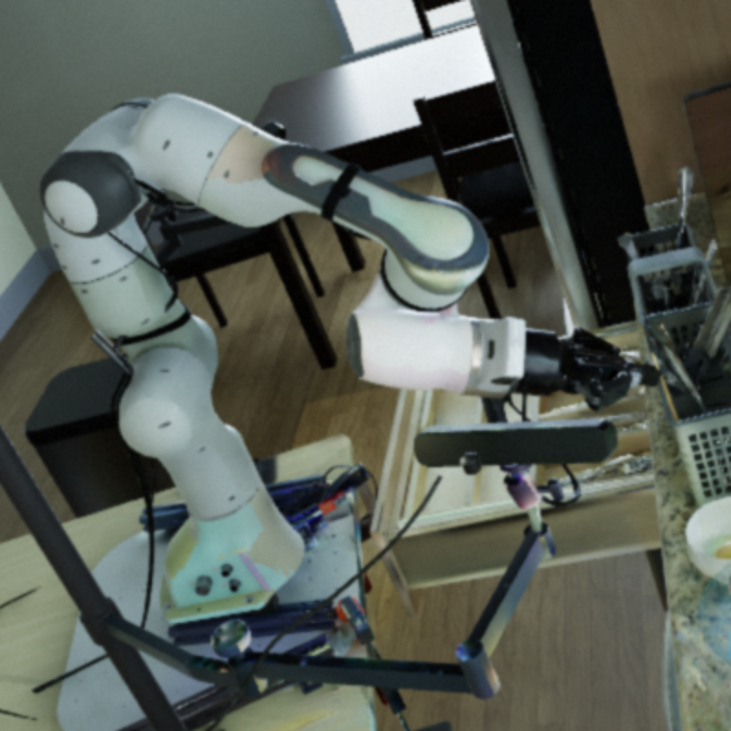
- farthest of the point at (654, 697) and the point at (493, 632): point at (654, 697)
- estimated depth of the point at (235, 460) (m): 1.65
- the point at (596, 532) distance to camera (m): 1.74
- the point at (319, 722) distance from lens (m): 1.56
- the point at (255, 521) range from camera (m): 1.70
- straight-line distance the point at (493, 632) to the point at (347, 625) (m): 0.57
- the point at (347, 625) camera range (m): 1.69
